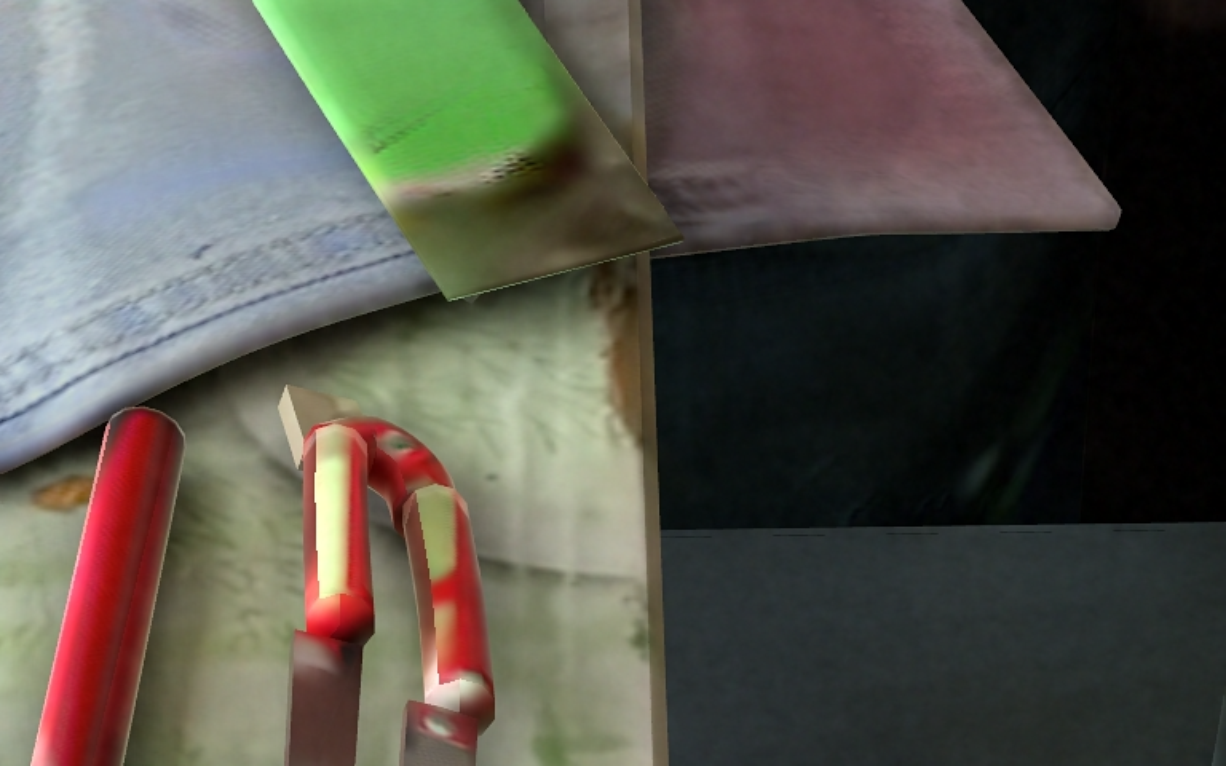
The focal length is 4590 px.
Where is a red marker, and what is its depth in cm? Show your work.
Pixel: (71, 707)
Endpoints: (71, 582), (156, 601)
Size in the image = sqrt((156 - 71)**2 + (601 - 582)**2) = 87 px
Real size ~ 1.1 cm
Depth = focal length * real size / size in the image = 4590 * 1.1 / 87 = 58.0 cm
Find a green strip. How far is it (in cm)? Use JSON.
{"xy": [514, 125], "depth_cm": 65.5}
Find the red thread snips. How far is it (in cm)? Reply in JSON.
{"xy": [399, 473], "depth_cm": 59.1}
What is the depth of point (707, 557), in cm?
125.2
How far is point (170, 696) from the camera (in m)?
0.572
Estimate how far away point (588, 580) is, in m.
0.591
